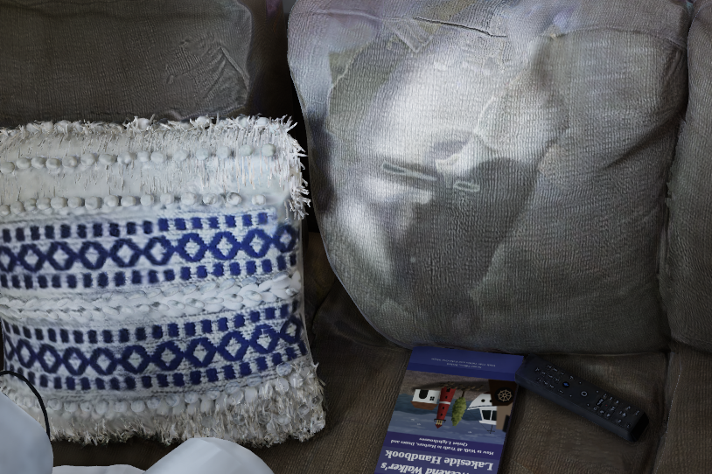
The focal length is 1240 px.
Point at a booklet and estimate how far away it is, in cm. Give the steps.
Pixel: (430, 428)
Opposite edges: (393, 409), (507, 435)
Size in the image = sqrt((507 - 393)^2 + (435 - 409)^2) = 117 px
True size ≈ 15.8 cm
Depth = focal length * true size / size in the image = 1240 * 15.8 / 117 = 167.5 cm
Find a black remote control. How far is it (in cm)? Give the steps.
Pixel: (535, 378)
Opposite edges: (520, 366), (644, 429)
Size in the image = sqrt((644 - 520)^2 + (429 - 366)^2) = 139 px
True size ≈ 18.1 cm
Depth = focal length * true size / size in the image = 1240 * 18.1 / 139 = 161.5 cm
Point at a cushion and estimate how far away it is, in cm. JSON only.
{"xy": [453, 150], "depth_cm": 156.4}
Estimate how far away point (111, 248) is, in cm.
159.4
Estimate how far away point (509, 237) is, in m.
1.581
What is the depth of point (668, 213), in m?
1.592
